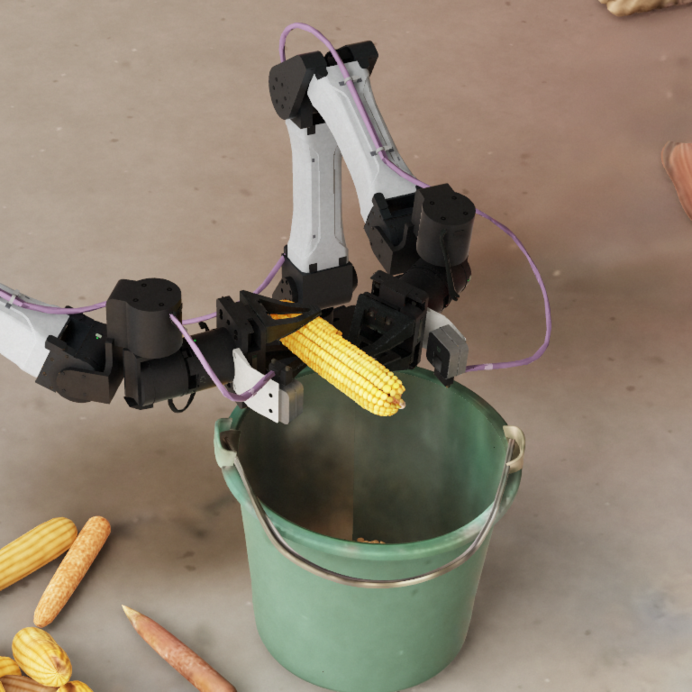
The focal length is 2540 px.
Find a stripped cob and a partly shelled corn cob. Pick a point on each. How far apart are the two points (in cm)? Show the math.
Stripped cob: pixel (76, 565), depth ~ 281.9 cm
Partly shelled corn cob: pixel (382, 395), depth ~ 251.4 cm
Difference in the image plane ~ 38.9 cm
Depth difference = 281.9 - 251.4 = 30.5 cm
Straight-line distance = sqrt(difference in the image plane**2 + depth difference**2) = sqrt(38.9**2 + 30.5**2) = 49.4 cm
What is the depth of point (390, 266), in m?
2.748
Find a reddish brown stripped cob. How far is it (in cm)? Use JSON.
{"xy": [179, 653], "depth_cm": 272.0}
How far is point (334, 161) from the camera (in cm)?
295.9
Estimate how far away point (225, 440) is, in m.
2.647
